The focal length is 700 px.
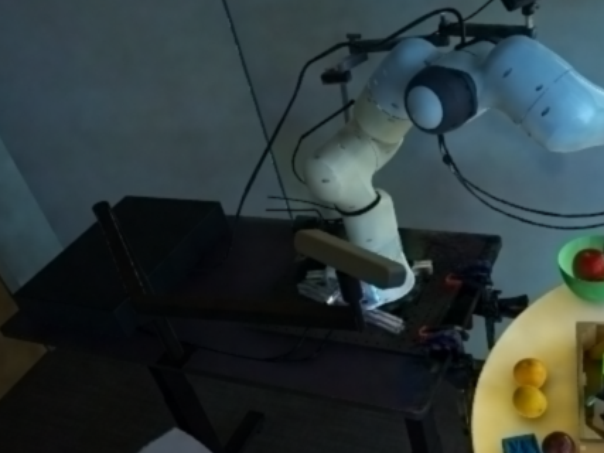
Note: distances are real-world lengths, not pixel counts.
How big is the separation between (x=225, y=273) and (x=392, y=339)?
56.7 centimetres

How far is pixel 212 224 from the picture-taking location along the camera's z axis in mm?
1992

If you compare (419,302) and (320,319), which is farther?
(419,302)

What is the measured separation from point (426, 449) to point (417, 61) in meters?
1.078

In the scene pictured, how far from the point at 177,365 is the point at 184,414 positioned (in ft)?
2.478

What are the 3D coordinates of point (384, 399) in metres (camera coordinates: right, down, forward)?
(0.161, 0.342, 1.350)

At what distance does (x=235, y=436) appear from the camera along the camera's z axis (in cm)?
261.5

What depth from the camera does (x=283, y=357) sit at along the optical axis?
5.021 ft

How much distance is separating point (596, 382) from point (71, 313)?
124.5 cm

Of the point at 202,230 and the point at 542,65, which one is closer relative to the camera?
the point at 542,65

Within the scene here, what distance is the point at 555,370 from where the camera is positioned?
49.62 inches

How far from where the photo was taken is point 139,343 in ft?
5.597

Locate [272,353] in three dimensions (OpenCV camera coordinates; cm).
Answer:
(-6.6, 28.3, 155.2)

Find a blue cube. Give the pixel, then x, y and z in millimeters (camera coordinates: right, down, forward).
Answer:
(517, 452), at (344, 362, 1075)

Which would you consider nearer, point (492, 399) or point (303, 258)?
point (492, 399)

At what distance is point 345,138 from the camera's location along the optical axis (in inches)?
53.38

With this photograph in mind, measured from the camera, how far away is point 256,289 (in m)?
1.770

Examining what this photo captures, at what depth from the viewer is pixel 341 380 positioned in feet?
4.678
